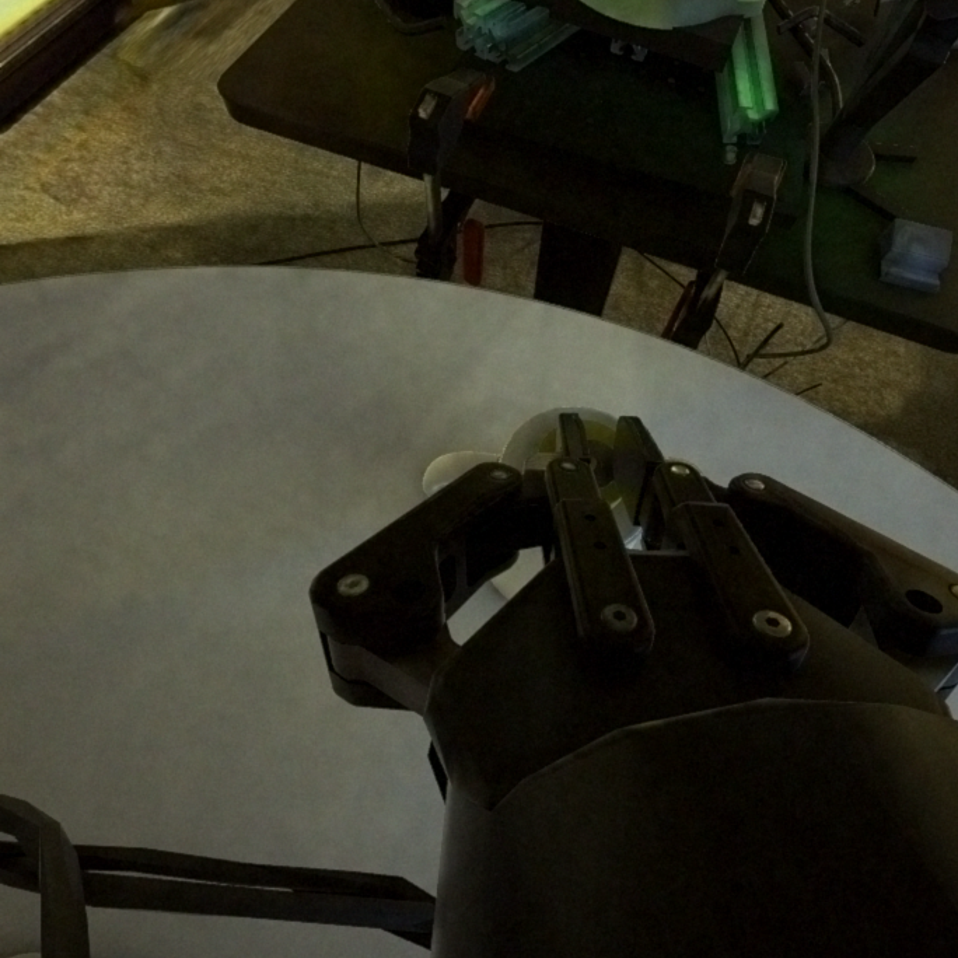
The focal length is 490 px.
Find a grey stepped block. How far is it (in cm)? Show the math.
Location: (925, 245)
Endpoints: (904, 285), (919, 224)
Apparent span = sqrt((919 - 904)^2 + (285 - 224)^2) = 63 px
Physical span: about 4.6 cm
Depth = focal length * physical span / apparent span = 490 * 4.6 / 63 = 35.8 cm
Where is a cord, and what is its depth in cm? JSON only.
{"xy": [829, 336], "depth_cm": 35.5}
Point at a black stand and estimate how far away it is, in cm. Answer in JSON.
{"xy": [901, 39], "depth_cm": 32.1}
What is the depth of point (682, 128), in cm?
38.6
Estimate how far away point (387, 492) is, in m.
0.29
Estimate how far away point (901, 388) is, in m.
1.25
